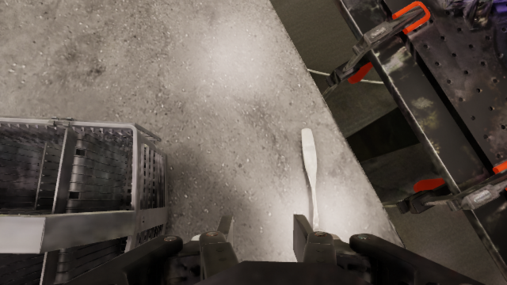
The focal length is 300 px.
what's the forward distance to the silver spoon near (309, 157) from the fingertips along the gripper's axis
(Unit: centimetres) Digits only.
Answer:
15.9
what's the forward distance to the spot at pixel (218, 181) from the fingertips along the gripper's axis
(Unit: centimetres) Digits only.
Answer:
15.9
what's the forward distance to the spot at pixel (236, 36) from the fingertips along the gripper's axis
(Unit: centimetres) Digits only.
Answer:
20.0
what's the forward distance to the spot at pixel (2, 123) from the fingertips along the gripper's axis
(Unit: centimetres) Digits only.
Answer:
5.2
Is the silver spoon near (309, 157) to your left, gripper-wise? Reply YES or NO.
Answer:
NO
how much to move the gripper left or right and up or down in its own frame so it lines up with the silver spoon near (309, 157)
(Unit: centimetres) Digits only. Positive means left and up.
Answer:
(-5.8, 3.2)
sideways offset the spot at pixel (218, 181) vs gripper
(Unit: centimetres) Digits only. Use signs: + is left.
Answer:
4.7
